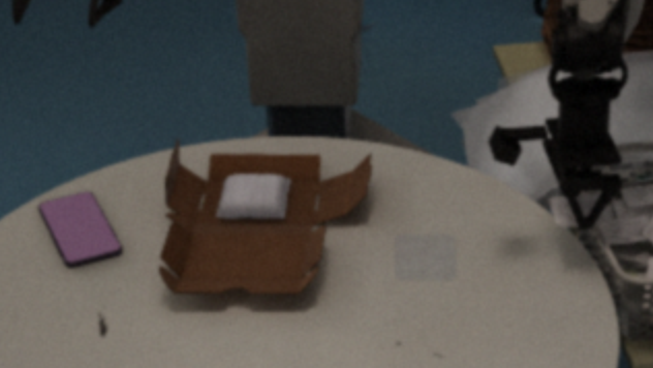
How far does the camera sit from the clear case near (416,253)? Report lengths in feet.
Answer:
5.8 feet, roughly.
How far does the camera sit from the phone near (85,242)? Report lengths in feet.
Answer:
6.0 feet, roughly.
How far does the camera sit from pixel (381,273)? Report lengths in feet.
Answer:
5.8 feet, roughly.
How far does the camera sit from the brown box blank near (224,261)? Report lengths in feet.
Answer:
5.8 feet, roughly.
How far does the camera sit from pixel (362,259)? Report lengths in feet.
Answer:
5.9 feet, roughly.
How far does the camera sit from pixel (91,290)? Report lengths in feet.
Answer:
5.8 feet, roughly.
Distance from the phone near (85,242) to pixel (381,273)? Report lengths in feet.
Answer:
roughly 1.2 feet
